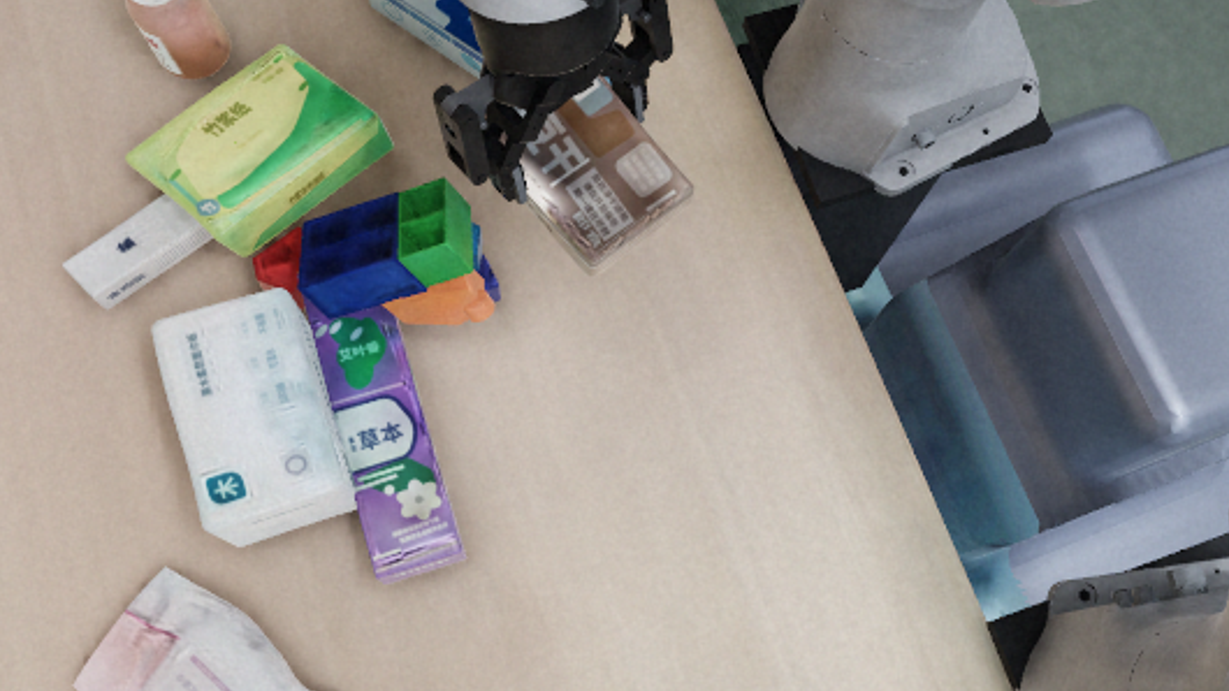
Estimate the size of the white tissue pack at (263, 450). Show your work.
Real span ≈ 15.5 cm
Edge pixels: (221, 304), (286, 530)
Span in pixels = sqrt((286 - 221)^2 + (530 - 304)^2) = 235 px
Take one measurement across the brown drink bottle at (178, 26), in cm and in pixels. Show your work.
Real span ≈ 5.2 cm
Edge pixels: (149, 43), (213, 7)
Span in pixels = sqrt((213 - 149)^2 + (43 - 7)^2) = 73 px
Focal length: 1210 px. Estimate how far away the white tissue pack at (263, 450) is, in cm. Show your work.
Depth = focal length * real span / span in pixels = 1210 * 15.5 / 235 = 79.8 cm
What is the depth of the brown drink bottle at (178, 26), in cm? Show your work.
Depth = focal length * real span / span in pixels = 1210 * 5.2 / 73 = 86.2 cm
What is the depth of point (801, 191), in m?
0.95
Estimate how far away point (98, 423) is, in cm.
83.6
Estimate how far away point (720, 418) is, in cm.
87.8
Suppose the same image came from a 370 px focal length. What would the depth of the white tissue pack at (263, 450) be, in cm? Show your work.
Depth = focal length * real span / span in pixels = 370 * 15.5 / 235 = 24.4 cm
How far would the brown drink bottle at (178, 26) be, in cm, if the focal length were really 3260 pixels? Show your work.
Depth = focal length * real span / span in pixels = 3260 * 5.2 / 73 = 232.2 cm
